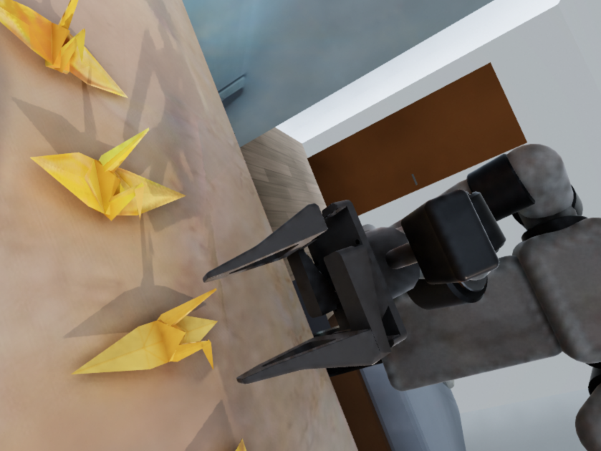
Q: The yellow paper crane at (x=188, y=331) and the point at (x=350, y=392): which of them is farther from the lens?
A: Between the yellow paper crane at (x=188, y=331) and the point at (x=350, y=392), the object deeper in the scene is the point at (x=350, y=392).
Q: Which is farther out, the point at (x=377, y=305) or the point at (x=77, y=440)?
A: As for the point at (x=377, y=305) and the point at (x=77, y=440), the farther away is the point at (x=377, y=305).
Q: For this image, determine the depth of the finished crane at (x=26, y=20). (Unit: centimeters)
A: The finished crane at (x=26, y=20) is at a depth of 21.5 cm.
